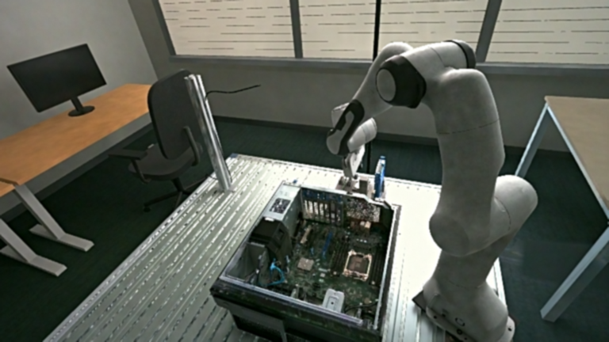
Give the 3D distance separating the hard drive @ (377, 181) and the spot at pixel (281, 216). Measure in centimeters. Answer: approx. 39.4 centimetres
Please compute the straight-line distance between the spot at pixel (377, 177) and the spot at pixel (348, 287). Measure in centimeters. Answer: approx. 40.5 centimetres
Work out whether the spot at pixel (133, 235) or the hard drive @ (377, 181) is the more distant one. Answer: the spot at pixel (133, 235)
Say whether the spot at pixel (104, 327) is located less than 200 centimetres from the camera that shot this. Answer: yes
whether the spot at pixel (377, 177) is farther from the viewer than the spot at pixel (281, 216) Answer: yes
